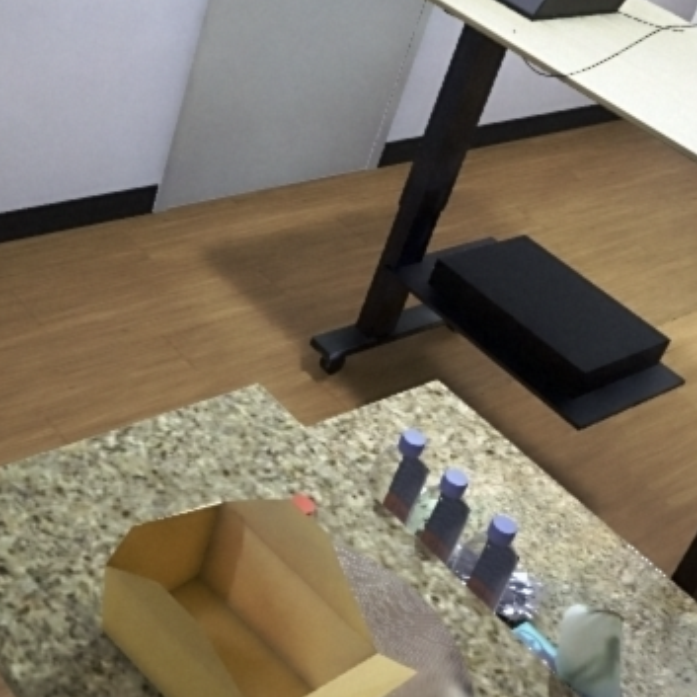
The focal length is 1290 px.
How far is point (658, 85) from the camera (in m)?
2.681
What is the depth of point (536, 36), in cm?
276.7
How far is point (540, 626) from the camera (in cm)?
163.0
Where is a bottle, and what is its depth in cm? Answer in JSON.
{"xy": [474, 565], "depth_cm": 148.2}
